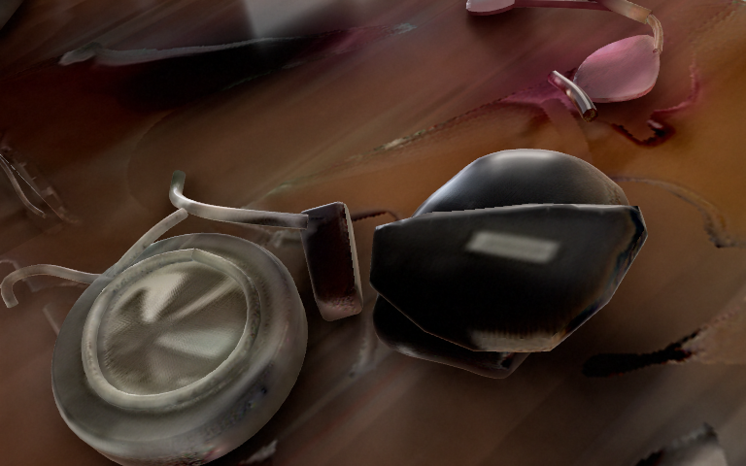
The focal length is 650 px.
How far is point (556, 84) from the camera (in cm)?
21.4
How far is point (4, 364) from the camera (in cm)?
19.2
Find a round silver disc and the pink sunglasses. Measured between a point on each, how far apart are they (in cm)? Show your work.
Round silver disc: pixel (239, 320), depth ≈ 16.7 cm
Pink sunglasses: pixel (626, 67), depth ≈ 22.1 cm
Offset across the image ≈ 14.5 cm
Depth offset = 22.1 - 16.7 = 5.4 cm
Total distance = sqrt(offset across the image^2 + depth offset^2) = sqrt(14.5^2 + 5.4^2) = 15.5 cm
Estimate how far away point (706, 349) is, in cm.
16.3
